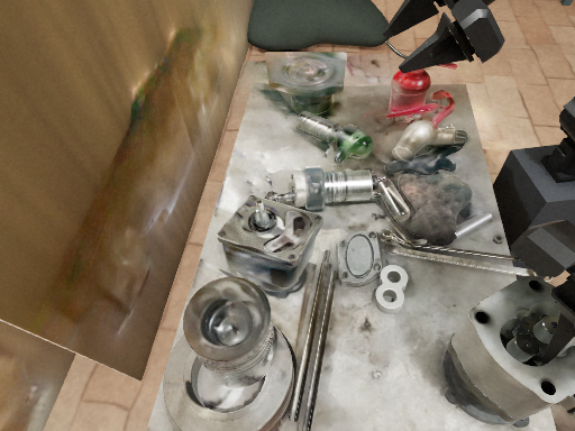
The Euclidean distance from the silver spanner seen at (394, 248) to the grey cover plate seen at (352, 268) measures 9 cm.
The point at (94, 214) has a depth from the camera of 57 cm.
The depth of the silver cylindrical component seen at (310, 183) is 62 cm.
